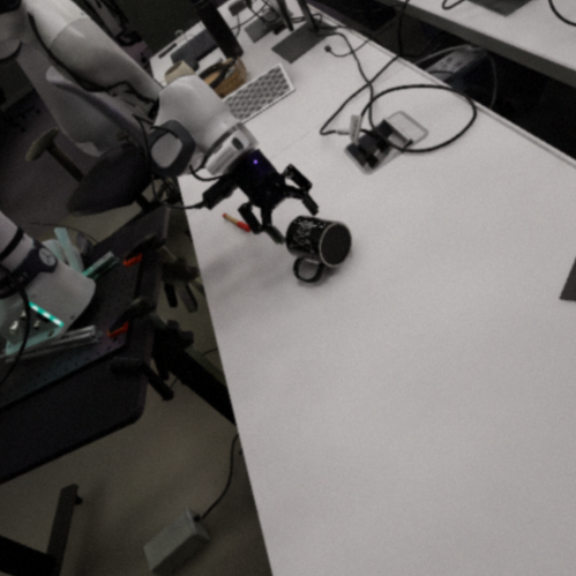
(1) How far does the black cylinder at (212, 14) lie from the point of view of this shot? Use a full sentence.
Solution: The black cylinder at (212, 14) is at a depth of 2.038 m.
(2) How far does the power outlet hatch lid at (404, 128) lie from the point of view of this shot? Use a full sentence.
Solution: The power outlet hatch lid at (404, 128) is at a depth of 1.214 m.
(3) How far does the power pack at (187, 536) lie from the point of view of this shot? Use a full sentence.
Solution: The power pack at (187, 536) is at a depth of 1.640 m.
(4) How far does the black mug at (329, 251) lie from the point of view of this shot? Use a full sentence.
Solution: The black mug at (329, 251) is at a depth of 0.998 m.
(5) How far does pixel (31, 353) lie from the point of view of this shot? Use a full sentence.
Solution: Pixel (31, 353) is at a depth of 1.119 m.
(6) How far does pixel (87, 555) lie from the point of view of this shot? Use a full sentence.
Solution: Pixel (87, 555) is at a depth of 1.901 m.
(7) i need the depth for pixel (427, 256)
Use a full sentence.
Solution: Relative to the camera, pixel (427, 256) sits at a depth of 0.921 m.
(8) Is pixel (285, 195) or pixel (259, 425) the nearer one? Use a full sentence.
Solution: Of pixel (285, 195) and pixel (259, 425), the lower depth value goes to pixel (259, 425).
